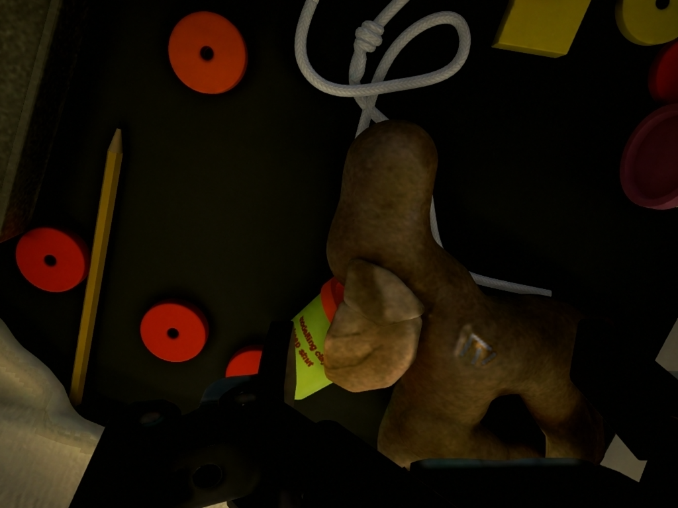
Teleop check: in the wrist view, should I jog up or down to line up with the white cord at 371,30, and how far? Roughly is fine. 4 inches up
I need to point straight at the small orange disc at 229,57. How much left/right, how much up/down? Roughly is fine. 3 inches to the left and 3 inches up
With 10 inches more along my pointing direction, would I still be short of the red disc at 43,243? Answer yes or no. no
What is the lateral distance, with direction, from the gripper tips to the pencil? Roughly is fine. 7 inches to the left
